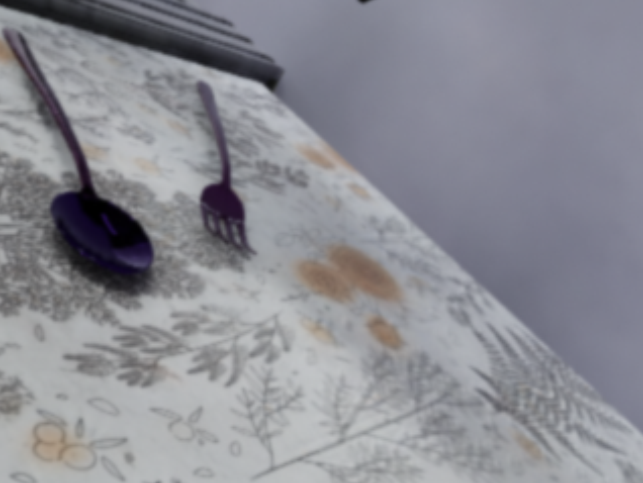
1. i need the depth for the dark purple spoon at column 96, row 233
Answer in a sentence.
The range from the camera to the dark purple spoon at column 96, row 233 is 0.297 metres.
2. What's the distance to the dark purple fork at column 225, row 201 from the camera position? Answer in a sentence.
In camera coordinates, the dark purple fork at column 225, row 201 has a depth of 0.379 metres.
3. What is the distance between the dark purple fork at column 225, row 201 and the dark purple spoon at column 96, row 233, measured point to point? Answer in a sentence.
The direct distance between the dark purple fork at column 225, row 201 and the dark purple spoon at column 96, row 233 works out to 0.092 metres.
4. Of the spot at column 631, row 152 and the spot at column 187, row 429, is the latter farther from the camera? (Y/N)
N.
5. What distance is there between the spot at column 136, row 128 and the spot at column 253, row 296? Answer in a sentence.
The segment joining the spot at column 136, row 128 and the spot at column 253, row 296 has a length of 0.131 metres.
